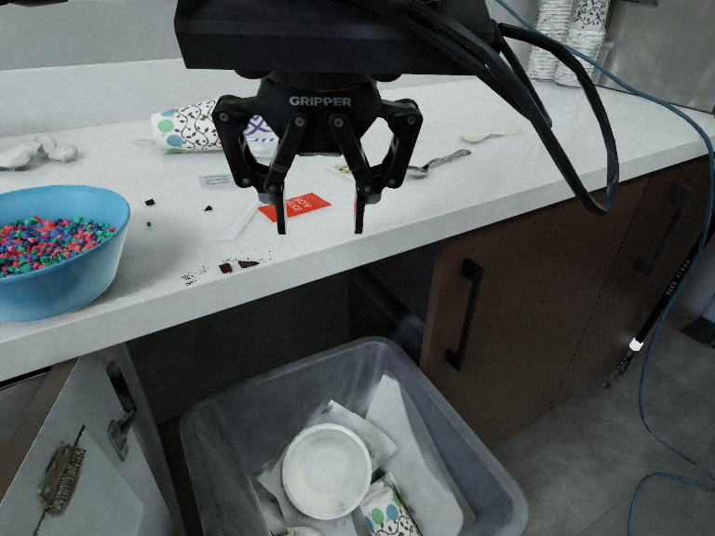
Query: What depth does the camera see the grey printed packet at (218,179) at (metres)?
Result: 0.647 metres
Query: Depth to the disposable bowl at (316,458), please. In metres, please.
Result: 0.824 metres
Query: How far does the blue bowl at (58,293) lie from the point of view of this shot (metres)?
Result: 0.376 metres
Query: State how much farther from the camera the point at (96,166) is than the point at (209,305). In metres, please.
Result: 0.216 metres
Query: Which one is less deep in the scene, the point at (186,345) or the point at (630,374)?
Result: the point at (186,345)
Query: At what distance from the camera does the point at (79,36) appear (metres)?
Result: 0.774 metres
Query: I'd like to know which is nearer the camera: the point at (111,394) or the point at (624,402).
Result: the point at (111,394)
